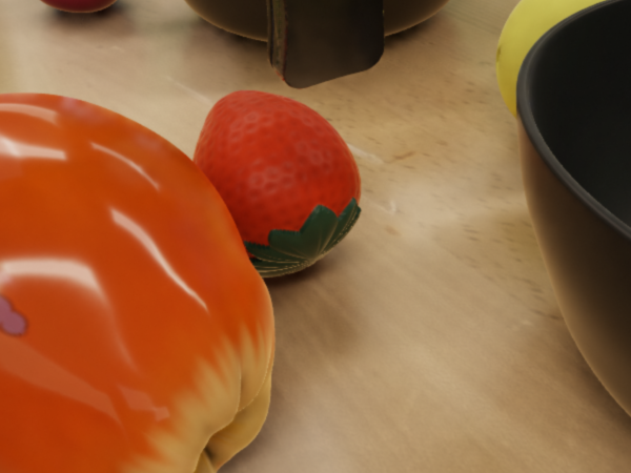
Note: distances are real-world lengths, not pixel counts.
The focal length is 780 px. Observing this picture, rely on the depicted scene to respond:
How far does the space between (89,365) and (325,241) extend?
91 millimetres

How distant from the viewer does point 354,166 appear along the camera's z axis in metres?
0.21

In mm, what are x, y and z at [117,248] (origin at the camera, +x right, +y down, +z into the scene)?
(-32, 2, 126)

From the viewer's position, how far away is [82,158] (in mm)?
132

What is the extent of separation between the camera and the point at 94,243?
0.410 ft

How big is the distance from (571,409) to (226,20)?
0.762 feet

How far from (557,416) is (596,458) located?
0.043ft

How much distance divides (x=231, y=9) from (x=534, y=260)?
0.18 metres

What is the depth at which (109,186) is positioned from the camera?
5.15 inches

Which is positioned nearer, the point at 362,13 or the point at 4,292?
the point at 4,292

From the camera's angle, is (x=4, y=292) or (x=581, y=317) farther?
(x=581, y=317)

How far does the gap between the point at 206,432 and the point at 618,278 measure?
0.07m

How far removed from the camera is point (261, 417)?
15.2 cm

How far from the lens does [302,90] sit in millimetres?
318

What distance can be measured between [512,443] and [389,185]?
0.355 feet

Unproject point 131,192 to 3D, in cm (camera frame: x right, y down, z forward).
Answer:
(-3.1, -0.7, 13.2)

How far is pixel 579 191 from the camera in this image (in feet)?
0.44

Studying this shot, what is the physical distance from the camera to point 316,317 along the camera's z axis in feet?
0.68

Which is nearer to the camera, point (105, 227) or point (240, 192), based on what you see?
point (105, 227)

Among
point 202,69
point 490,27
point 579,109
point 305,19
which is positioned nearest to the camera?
point 305,19

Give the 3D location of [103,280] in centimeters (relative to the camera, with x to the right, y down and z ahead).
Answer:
(-3.4, 0.7, 12.4)

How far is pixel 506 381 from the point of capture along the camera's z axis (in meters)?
0.19

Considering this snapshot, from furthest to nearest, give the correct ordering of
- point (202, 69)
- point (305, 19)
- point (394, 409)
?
1. point (202, 69)
2. point (394, 409)
3. point (305, 19)
